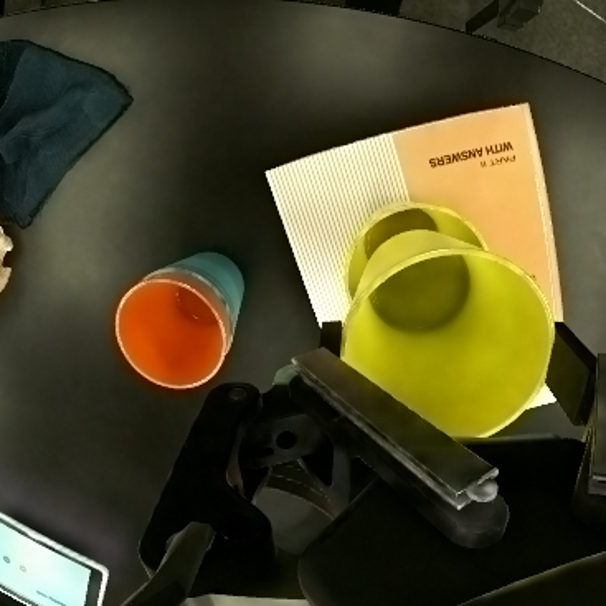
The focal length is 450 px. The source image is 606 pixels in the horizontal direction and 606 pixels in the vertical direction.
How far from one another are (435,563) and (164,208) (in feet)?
1.134

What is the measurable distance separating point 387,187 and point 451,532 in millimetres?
258

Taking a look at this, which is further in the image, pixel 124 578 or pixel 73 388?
pixel 124 578

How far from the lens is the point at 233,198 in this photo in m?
0.347

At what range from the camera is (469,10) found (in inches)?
33.43

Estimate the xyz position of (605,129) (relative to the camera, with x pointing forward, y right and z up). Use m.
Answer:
(0.289, 0.240, 0.149)

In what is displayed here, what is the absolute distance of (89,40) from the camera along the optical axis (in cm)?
30.6

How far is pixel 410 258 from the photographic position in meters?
0.134

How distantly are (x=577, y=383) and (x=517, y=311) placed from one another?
49 millimetres

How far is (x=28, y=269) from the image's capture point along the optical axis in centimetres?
38.8

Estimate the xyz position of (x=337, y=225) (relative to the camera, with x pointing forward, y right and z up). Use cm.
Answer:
(30.4, 2.3, 5.3)

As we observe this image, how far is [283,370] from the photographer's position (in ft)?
0.421

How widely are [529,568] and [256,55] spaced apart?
0.346 m

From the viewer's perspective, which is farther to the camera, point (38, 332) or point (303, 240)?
point (38, 332)

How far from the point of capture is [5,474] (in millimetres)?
509

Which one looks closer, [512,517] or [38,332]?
[512,517]

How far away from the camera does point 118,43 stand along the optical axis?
1.006 ft
